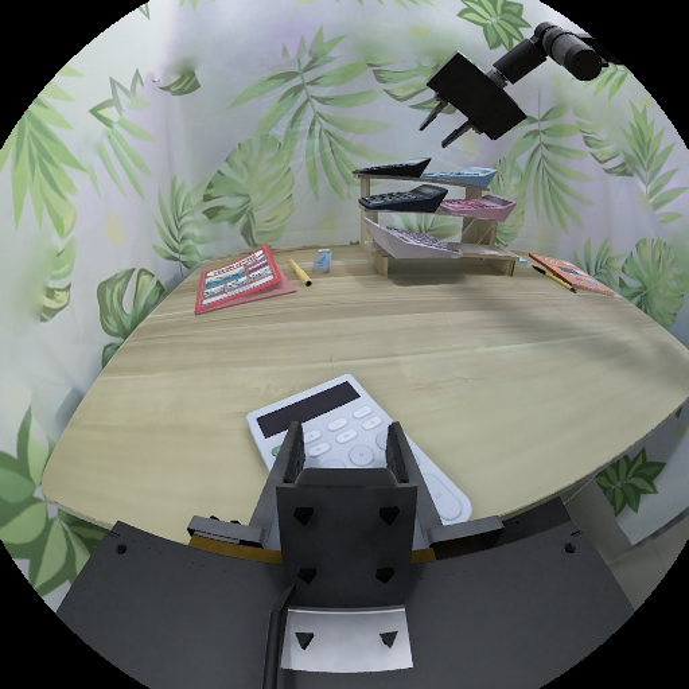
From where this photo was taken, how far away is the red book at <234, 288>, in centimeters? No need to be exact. 39cm
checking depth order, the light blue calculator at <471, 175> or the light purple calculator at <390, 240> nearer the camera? the light purple calculator
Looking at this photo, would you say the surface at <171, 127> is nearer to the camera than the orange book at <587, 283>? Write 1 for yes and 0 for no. 1
